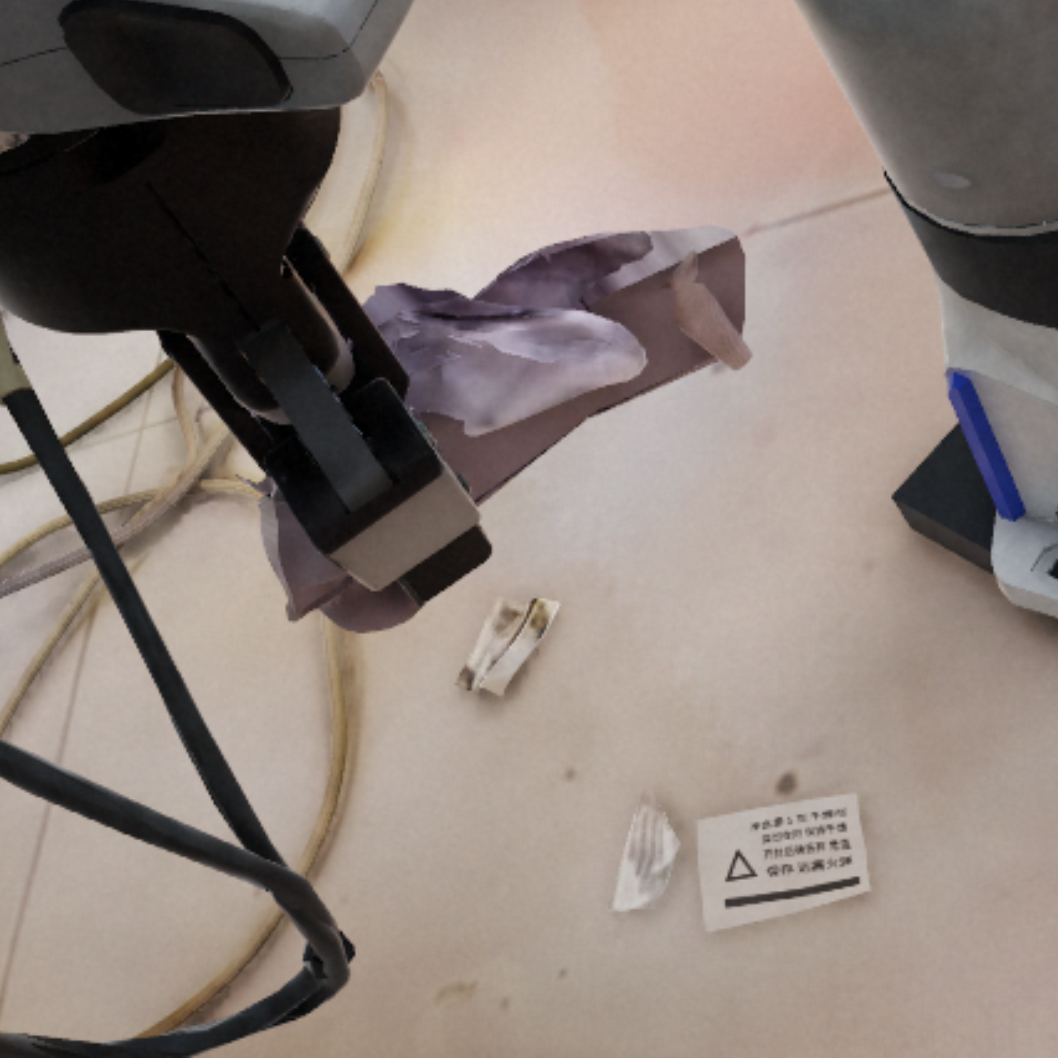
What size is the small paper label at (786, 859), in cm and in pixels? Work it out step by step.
True size ≈ 5.4 cm
Opposite edges: (700, 876), (863, 844)
Apparent size = √((863 − 700)² + (876 − 844)²) = 166 px
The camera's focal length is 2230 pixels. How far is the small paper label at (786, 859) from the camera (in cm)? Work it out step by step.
Distance = focal length × true size / apparent size = 2230 × 5.4 / 166 = 72.5 cm
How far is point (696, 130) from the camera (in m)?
0.935
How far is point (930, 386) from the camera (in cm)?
78.6
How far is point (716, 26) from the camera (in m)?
0.971
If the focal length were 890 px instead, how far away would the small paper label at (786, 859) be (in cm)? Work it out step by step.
Distance = focal length × true size / apparent size = 890 × 5.4 / 166 = 29.0 cm
